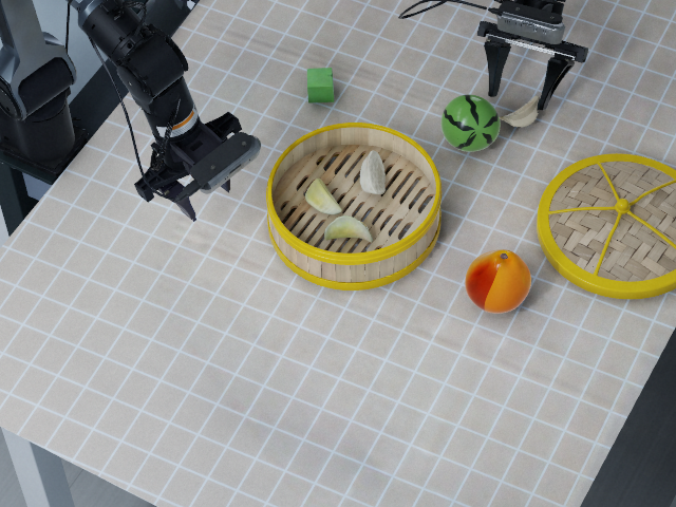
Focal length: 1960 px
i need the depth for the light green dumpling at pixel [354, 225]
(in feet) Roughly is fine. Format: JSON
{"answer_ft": 8}
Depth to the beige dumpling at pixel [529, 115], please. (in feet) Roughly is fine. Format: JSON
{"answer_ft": 8}
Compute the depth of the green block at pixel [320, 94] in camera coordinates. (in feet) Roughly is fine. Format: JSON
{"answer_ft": 9}
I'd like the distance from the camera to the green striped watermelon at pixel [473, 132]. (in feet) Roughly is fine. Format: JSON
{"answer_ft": 8}
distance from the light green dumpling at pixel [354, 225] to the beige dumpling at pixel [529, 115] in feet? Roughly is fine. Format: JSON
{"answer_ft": 1}
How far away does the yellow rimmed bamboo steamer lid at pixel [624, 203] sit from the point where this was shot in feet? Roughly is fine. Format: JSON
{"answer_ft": 8}
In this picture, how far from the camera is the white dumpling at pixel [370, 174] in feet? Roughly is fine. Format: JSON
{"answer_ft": 8}
